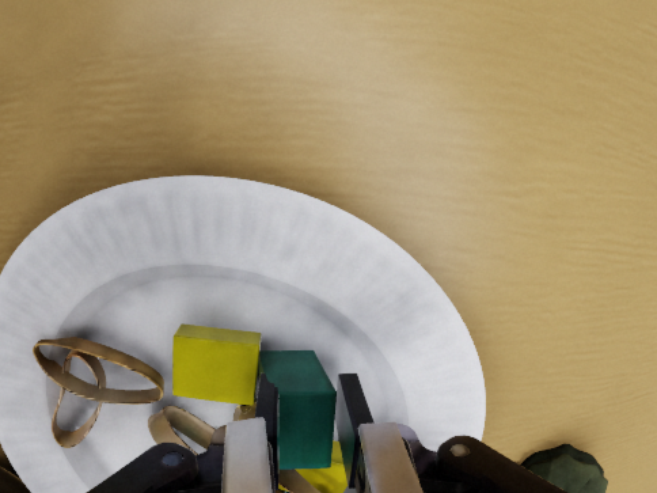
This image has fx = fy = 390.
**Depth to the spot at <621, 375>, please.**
Approximately 17.6 cm.

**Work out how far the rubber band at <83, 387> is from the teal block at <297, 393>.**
Approximately 8.7 cm.

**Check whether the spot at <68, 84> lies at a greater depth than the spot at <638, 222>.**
No.

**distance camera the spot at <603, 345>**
Approximately 17.0 cm.

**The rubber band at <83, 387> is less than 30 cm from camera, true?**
Yes.

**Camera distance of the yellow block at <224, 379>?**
Approximately 13.5 cm.

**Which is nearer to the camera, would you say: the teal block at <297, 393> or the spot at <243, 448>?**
The spot at <243, 448>.

